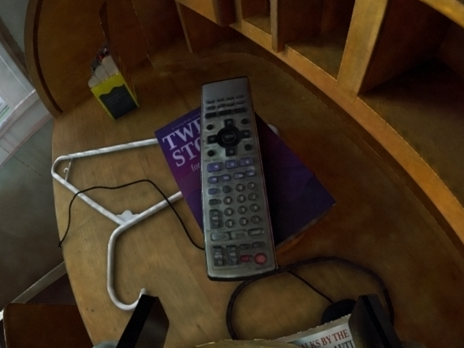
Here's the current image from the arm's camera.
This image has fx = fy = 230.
Measured from the fingertips, the remote control at x=227, y=100 is 17.7 centimetres away.
Per the wrist feed, pointing the jaws at pixel x=448, y=105 needs a move up.
Taken left-right from the claw, the white clothes hanger at x=127, y=215 is located 17.2 centimetres to the left.
To be in line with pixel x=298, y=328, the fingertips should slide 4.1 centimetres to the right.
Ignoring sideways offset, the white clothes hanger at x=127, y=215 is ahead of the fingertips along the tool axis by 16.0 centimetres.
To be level with pixel x=298, y=328, the gripper must still advance 6.6 centimetres.
